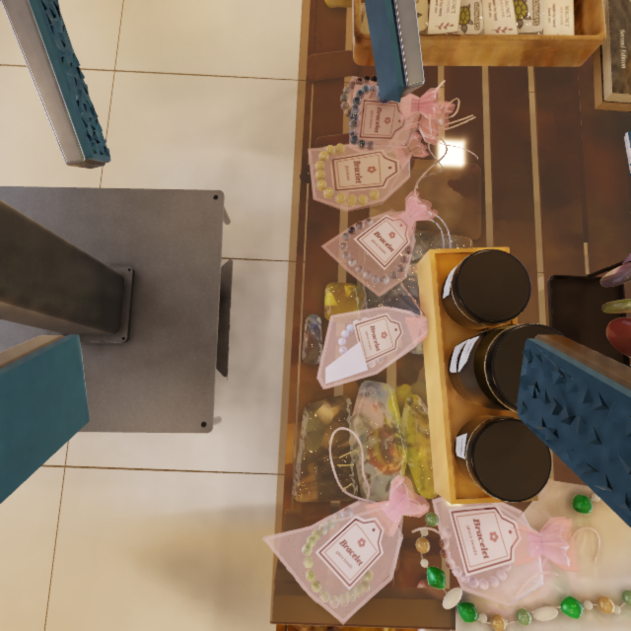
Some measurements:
Query: to get to the pink pouch at (328, 556), which way does the gripper go and how far on each axis
Result: 0.7 inches to the right, then 10.9 inches down, then 10.2 inches forward
Query: tcp to the black candle tin at (456, 317) along the approach axis, how far
Result: around 11.9 inches
Query: What's the fingertip-to-target distance if the target is pixel (462, 282)?
Result: around 12.3 inches
Query: In this image, is pixel (446, 290) less than 21 inches from the tips of the fingers?
Result: yes
Query: In this picture, the black candle tin at (456, 317) is left of the gripper or right?
Result: right
